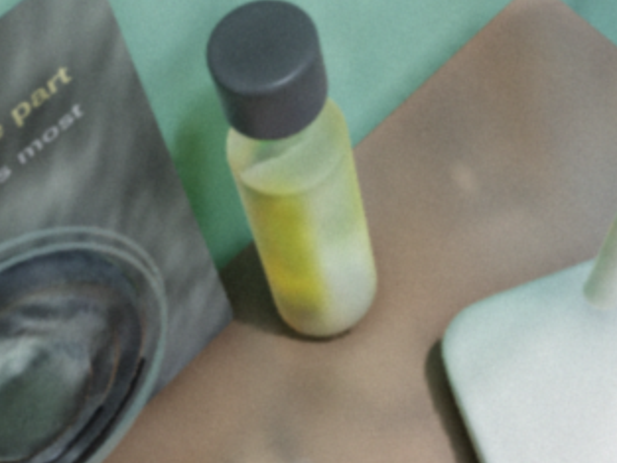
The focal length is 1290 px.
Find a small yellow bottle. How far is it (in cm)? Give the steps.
Pixel: (316, 255)
Edge pixels: (254, 241), (362, 205)
Span in pixels = sqrt((362 - 254)^2 + (241 - 205)^2) = 114 px
Real span: about 3.5 cm
Depth = focal length * real span / span in pixels = 1290 * 3.5 / 114 = 39.6 cm
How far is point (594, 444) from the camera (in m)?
0.395
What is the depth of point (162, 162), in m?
0.368
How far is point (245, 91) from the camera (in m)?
0.336
